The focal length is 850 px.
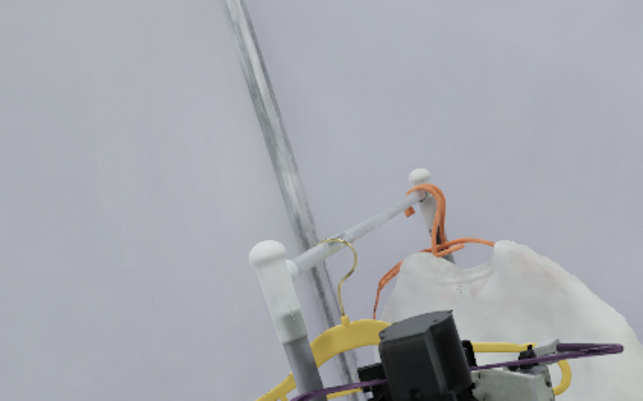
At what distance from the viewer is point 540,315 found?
3.507 feet

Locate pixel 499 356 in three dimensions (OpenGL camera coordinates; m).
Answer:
(0.242, -0.212, -1.140)

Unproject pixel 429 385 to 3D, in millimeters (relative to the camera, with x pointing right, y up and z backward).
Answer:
(74, -127, -574)

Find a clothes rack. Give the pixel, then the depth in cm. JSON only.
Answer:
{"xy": [288, 325], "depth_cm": 70.7}

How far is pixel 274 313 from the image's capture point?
71.1 centimetres

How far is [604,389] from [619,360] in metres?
0.041

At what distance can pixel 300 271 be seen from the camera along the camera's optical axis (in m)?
0.752

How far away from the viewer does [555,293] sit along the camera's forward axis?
1.031 m

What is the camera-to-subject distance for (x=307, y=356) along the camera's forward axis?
28.00 inches

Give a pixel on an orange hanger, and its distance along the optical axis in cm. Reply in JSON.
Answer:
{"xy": [435, 246], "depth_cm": 116.4}

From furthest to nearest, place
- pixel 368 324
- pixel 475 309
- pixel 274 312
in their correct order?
pixel 475 309, pixel 368 324, pixel 274 312

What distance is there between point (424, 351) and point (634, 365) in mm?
529

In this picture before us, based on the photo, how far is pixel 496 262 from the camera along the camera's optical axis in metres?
1.068

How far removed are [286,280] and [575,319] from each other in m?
0.467

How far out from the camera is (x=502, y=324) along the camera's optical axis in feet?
3.647

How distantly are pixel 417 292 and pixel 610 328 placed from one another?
0.279 m

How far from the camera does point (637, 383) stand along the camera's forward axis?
995 mm

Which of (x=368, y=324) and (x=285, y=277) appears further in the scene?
(x=368, y=324)
